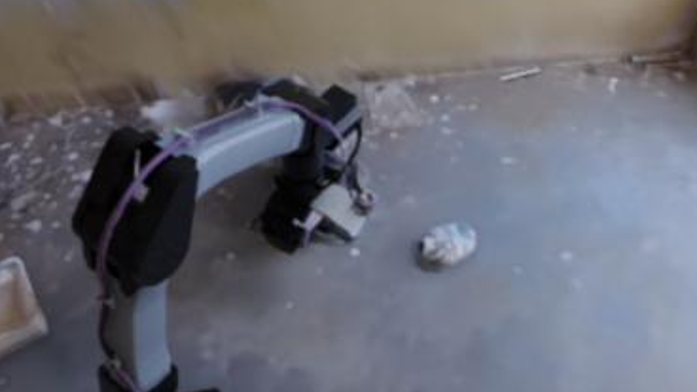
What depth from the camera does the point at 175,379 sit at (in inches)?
31.28

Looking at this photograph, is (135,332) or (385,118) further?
(385,118)

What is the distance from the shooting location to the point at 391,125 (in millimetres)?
1250

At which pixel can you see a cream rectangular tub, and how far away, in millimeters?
(0, 324), 950 millimeters

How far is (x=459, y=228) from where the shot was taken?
1077 millimetres

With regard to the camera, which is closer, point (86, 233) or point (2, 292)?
point (86, 233)

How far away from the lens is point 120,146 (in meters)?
0.595

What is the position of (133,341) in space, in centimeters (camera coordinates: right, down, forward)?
(-22.8, 15.6, 69.3)

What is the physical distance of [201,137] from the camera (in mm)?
634

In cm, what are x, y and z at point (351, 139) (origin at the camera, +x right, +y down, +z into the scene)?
(0.8, -10.7, 118.9)

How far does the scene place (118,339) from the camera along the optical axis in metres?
0.698

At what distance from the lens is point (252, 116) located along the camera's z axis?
688mm

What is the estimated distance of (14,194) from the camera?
112.9 cm

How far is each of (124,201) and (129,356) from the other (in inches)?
9.33

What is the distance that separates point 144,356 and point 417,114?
2.440ft

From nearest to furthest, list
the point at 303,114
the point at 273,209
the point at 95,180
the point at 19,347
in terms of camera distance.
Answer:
the point at 95,180 < the point at 303,114 < the point at 273,209 < the point at 19,347

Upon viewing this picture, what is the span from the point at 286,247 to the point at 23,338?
398 mm

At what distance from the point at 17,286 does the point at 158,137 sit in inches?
19.97
